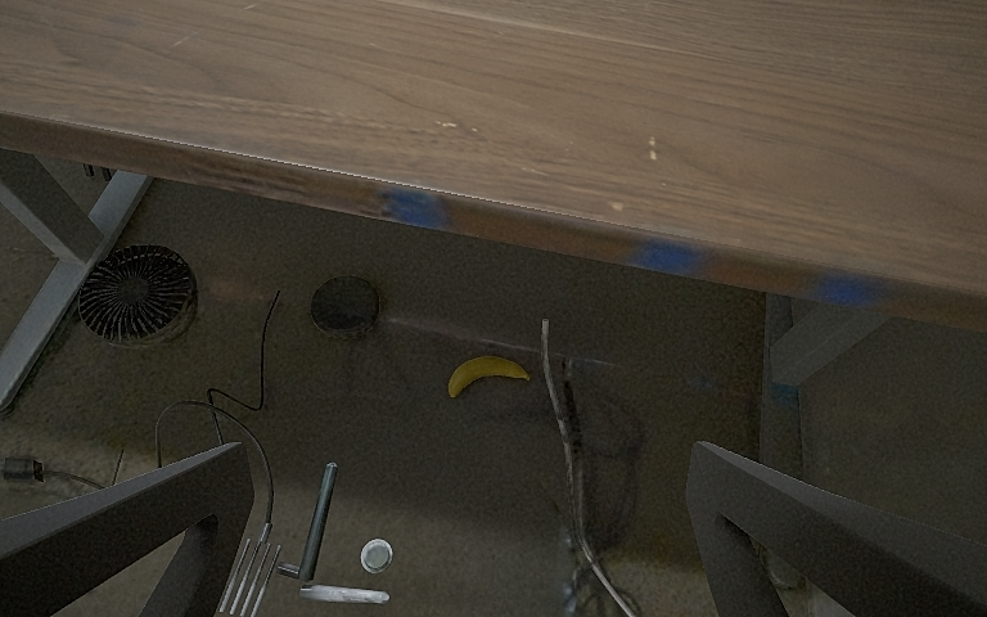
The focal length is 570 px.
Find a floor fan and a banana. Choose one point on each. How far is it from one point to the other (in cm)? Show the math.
Floor fan: at (157, 302), depth ≈ 106.1 cm
Banana: at (472, 370), depth ≈ 108.7 cm
Difference in the image plane ≈ 60.0 cm
Depth difference = 108.7 - 106.1 = 2.6 cm
Total distance = sqrt(difference in the image plane^2 + depth difference^2) = sqrt(60.0^2 + 2.6^2) = 60.1 cm
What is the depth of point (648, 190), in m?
0.222
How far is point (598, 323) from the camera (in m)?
1.195
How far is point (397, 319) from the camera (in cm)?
117.1
